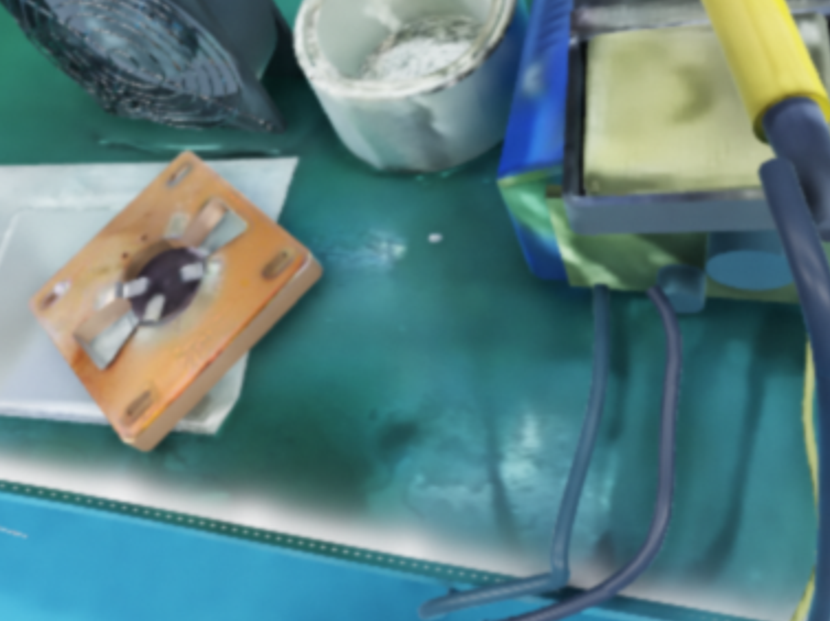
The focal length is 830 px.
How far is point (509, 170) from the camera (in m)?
0.27
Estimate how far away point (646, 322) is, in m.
0.31
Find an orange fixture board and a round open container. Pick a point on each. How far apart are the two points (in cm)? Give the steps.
Orange fixture board: pixel (190, 227), depth: about 38.2 cm
Round open container: pixel (370, 51), depth: about 41.8 cm
Difference across the image: about 12.2 cm
Depth difference = 41.8 - 38.2 = 3.6 cm
Distance = sqrt(difference across the image^2 + depth difference^2) = sqrt(12.2^2 + 3.6^2) = 12.7 cm
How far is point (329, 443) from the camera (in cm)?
32.3
